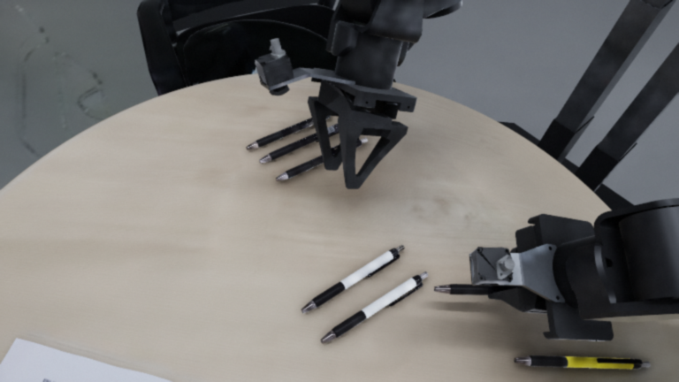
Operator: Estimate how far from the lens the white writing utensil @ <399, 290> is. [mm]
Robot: 499 millimetres
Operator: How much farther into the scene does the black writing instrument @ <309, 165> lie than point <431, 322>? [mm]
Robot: 106 millimetres
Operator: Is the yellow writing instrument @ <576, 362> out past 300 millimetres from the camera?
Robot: yes
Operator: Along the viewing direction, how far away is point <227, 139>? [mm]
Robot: 628 millimetres
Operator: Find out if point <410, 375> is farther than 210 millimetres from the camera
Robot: yes
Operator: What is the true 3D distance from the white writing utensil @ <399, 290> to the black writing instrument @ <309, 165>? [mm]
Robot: 203 millimetres
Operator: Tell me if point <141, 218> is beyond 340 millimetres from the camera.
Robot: yes
